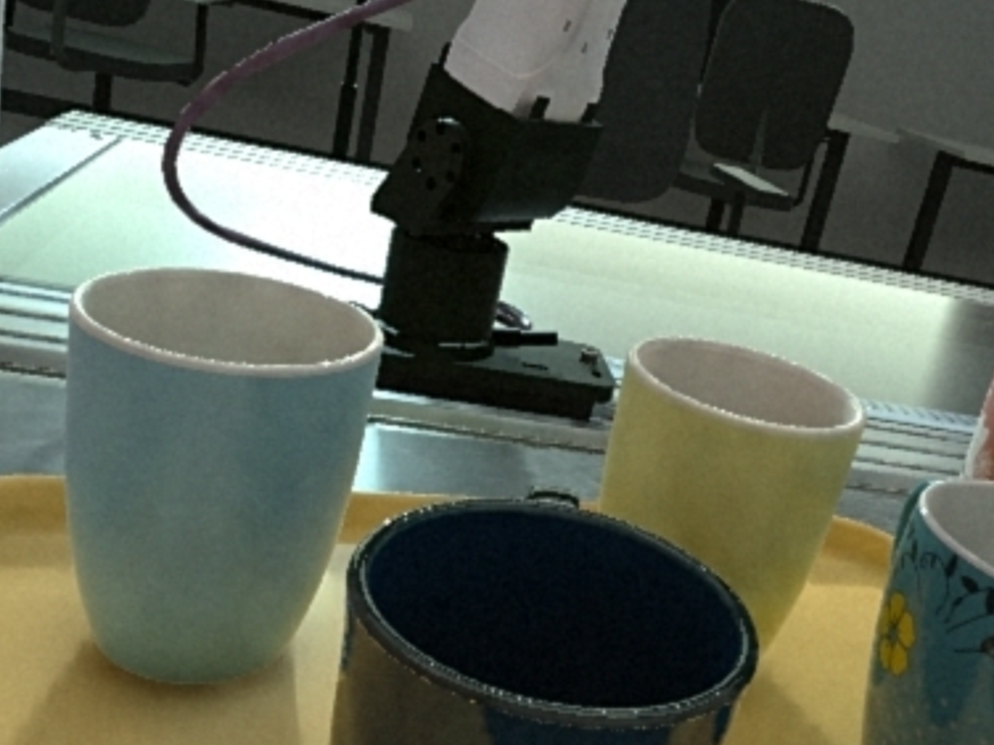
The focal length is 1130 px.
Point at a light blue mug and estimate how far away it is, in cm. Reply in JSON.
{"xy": [191, 540], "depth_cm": 29.4}
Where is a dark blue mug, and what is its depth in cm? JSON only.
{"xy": [551, 669], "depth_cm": 30.0}
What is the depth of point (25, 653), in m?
0.32
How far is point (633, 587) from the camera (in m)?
0.29
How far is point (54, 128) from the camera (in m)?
0.98
